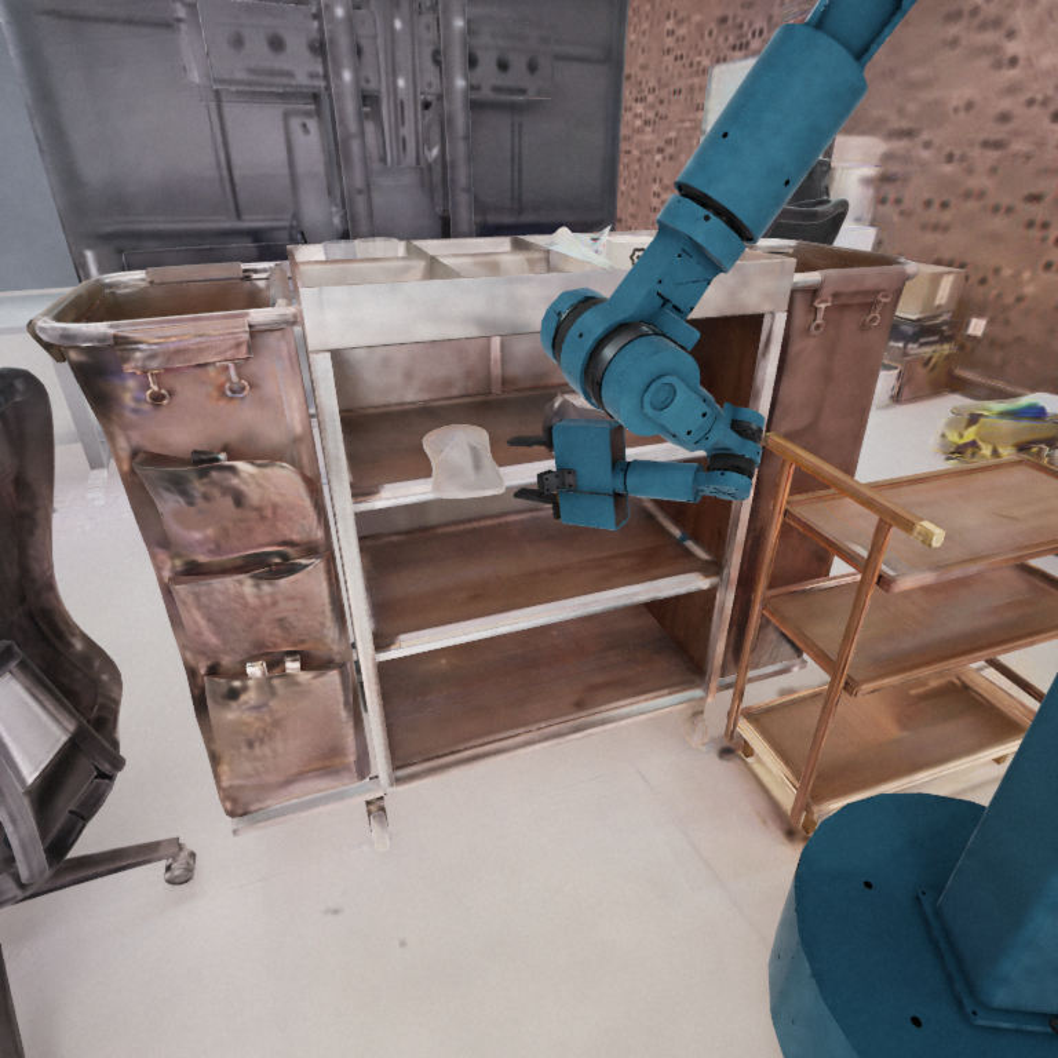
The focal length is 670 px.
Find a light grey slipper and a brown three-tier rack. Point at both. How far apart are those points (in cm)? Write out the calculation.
Light grey slipper: at (471, 455), depth: about 106.8 cm
Brown three-tier rack: at (965, 551), depth: about 114.2 cm
Difference across the image: about 85.2 cm
Depth difference = 114.2 - 106.8 = 7.4 cm
Distance = sqrt(difference across the image^2 + depth difference^2) = sqrt(85.2^2 + 7.4^2) = 85.5 cm
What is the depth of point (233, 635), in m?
1.071
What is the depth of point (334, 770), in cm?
129.4
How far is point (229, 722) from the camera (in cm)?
112.8
